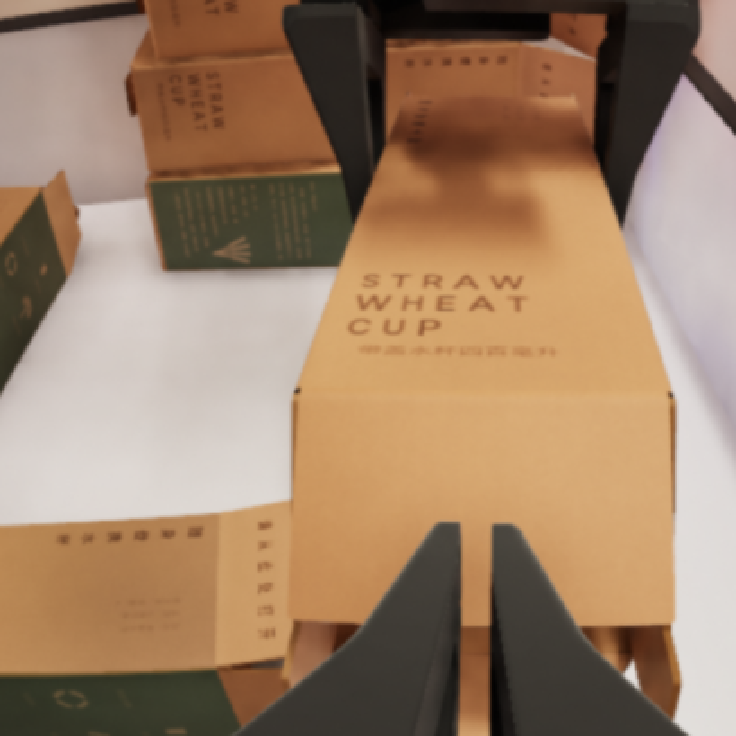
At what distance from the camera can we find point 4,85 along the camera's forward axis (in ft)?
1.81

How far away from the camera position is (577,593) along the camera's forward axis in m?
0.14

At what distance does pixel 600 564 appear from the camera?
0.14m

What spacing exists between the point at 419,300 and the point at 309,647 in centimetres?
6.9

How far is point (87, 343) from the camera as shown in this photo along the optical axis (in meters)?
0.50

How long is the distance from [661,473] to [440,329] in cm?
5.0

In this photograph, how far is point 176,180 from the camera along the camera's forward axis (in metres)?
0.50

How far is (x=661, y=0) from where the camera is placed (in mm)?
212

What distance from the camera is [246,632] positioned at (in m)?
0.28

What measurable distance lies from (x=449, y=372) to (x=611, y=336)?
0.104 feet

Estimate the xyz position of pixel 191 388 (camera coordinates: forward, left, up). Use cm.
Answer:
(46.6, 8.9, -1.1)

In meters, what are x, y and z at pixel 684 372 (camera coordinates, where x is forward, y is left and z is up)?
(0.447, -0.157, -0.004)

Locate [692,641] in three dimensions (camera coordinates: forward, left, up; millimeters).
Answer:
(333, -120, -107)

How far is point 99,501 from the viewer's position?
0.41 metres

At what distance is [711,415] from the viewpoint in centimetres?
42.3

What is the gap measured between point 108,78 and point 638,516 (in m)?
0.51
